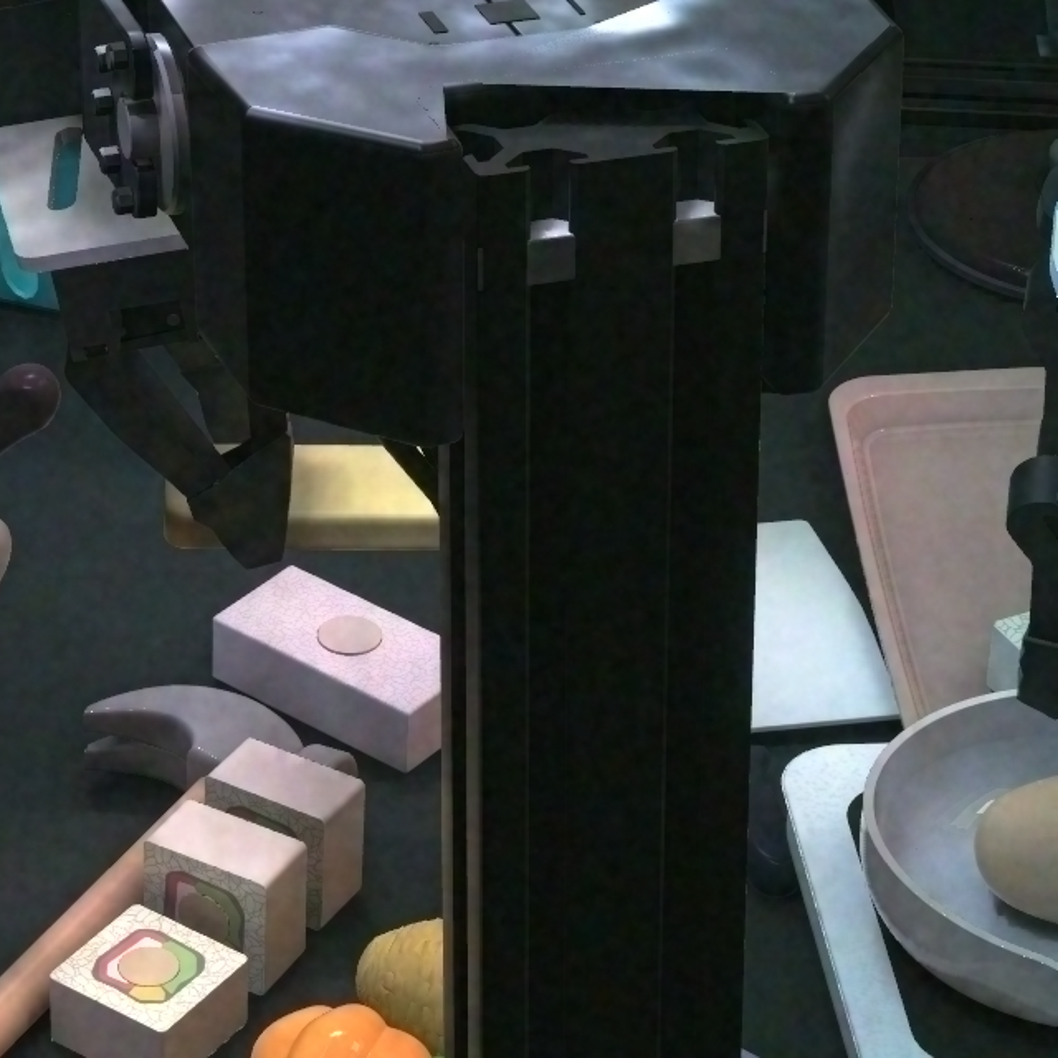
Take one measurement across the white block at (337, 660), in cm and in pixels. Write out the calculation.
Real size ≈ 4.1 cm
Endpoints: (306, 723), (367, 602)
Size in pixels = √((367 − 306)² + (723 − 602)²) = 136 px
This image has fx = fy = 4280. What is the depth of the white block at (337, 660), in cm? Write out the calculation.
Distance = focal length × real size / size in pixels = 4280 × 4.1 / 136 = 129.0 cm
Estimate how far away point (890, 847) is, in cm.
109.3
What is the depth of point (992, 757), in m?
1.120
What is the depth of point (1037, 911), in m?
1.070
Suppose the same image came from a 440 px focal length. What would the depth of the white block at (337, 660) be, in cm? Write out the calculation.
Distance = focal length × real size / size in pixels = 440 × 4.1 / 136 = 13.3 cm
